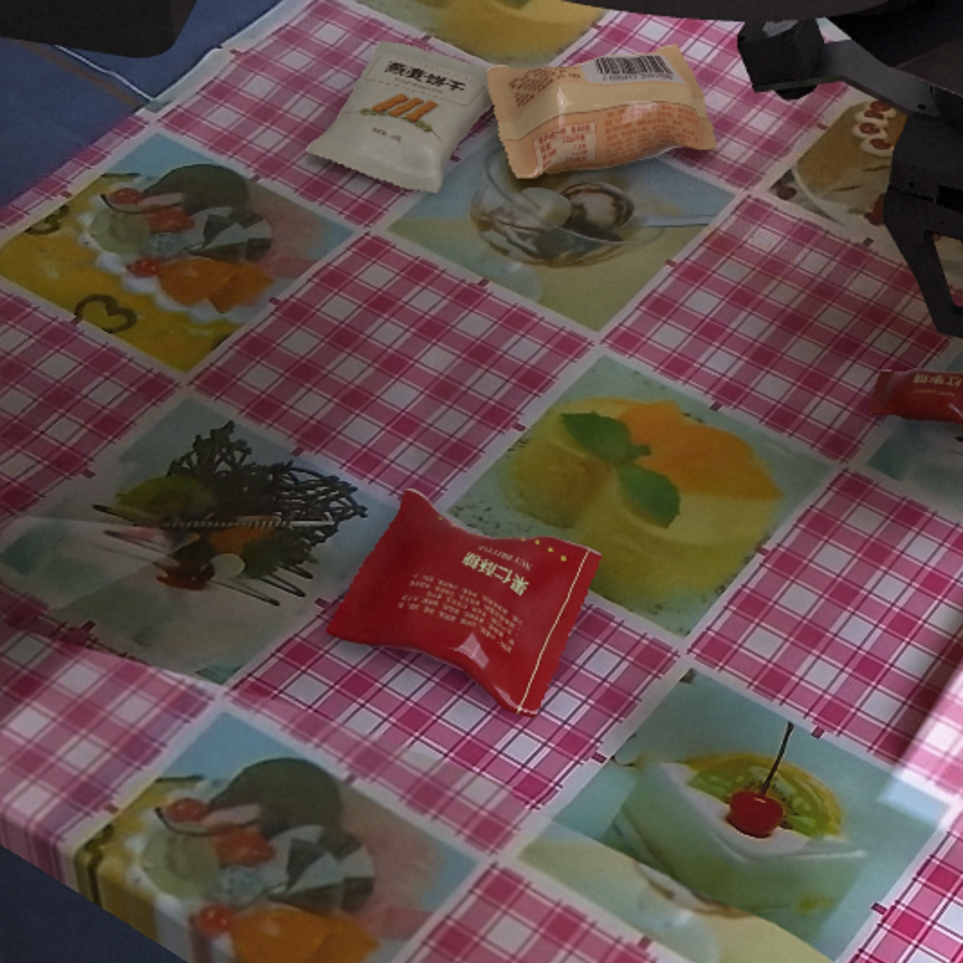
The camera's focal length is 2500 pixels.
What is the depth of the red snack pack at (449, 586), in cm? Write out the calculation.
Actual size ≈ 8.5 cm
Opposite edges: (369, 552), (568, 637)
Size in pixels = √((568 − 369)² + (637 − 552)²) = 216 px
Distance = focal length × actual size / size in pixels = 2500 × 8.5 / 216 = 98.4 cm
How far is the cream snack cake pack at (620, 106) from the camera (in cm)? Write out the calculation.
Actual size ≈ 10.0 cm
Opposite edges: (498, 124), (703, 95)
Size in pixels = √((703 − 498)² + (124 − 95)²) = 207 px
Distance = focal length × actual size / size in pixels = 2500 × 10.0 / 207 = 120.8 cm
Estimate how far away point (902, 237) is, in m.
0.970
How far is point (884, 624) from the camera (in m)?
0.993
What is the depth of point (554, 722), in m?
0.947
